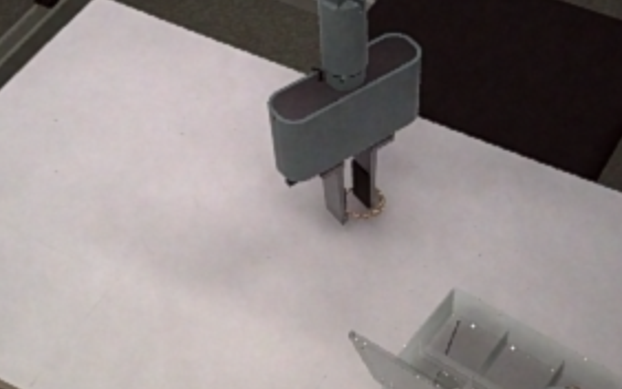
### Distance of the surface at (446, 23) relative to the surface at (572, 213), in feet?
1.8ft

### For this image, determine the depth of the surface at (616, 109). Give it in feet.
5.5ft

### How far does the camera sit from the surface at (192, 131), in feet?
4.7ft

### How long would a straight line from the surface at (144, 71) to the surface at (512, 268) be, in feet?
1.6ft

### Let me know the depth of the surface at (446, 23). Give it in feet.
5.9ft

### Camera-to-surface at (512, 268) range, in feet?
4.3ft

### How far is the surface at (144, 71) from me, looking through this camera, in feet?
4.9ft

